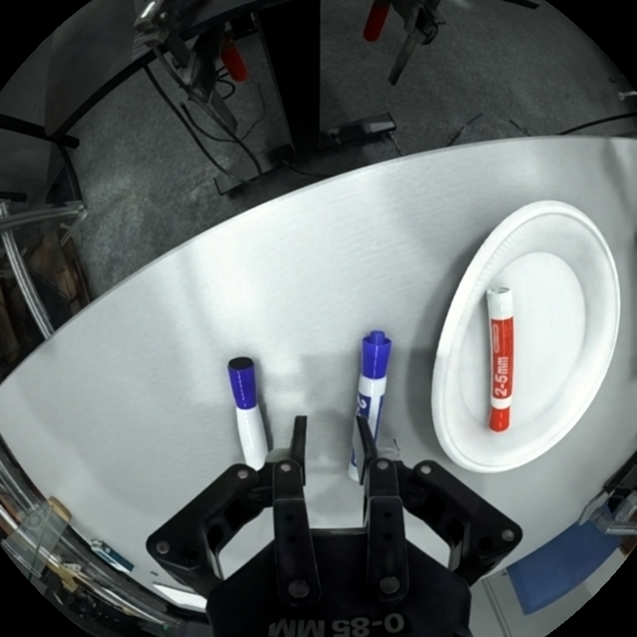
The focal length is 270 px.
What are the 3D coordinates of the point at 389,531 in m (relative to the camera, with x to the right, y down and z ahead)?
(0.023, 0.069, 0.066)

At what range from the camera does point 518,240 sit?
0.436 feet

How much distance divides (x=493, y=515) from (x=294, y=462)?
0.282 ft

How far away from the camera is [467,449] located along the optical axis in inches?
6.54

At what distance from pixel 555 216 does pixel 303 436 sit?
21.3 centimetres

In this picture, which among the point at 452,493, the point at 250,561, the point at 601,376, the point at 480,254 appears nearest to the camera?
the point at 250,561

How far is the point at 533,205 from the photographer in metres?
0.122

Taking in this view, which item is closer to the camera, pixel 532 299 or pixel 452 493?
pixel 452 493

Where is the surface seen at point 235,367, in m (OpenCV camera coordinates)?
(-0.051, 0.030, 0.159)

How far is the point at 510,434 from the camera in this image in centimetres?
18.5

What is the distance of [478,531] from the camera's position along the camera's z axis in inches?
2.43

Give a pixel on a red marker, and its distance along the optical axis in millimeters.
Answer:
(503, 381), 159 millimeters

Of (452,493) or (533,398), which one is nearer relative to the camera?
(452,493)

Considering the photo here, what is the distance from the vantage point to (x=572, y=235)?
132 mm

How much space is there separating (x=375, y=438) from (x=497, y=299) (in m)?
0.125

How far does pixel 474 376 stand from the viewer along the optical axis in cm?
17.6

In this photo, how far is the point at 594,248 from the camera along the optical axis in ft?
0.427

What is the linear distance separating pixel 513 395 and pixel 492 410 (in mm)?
29
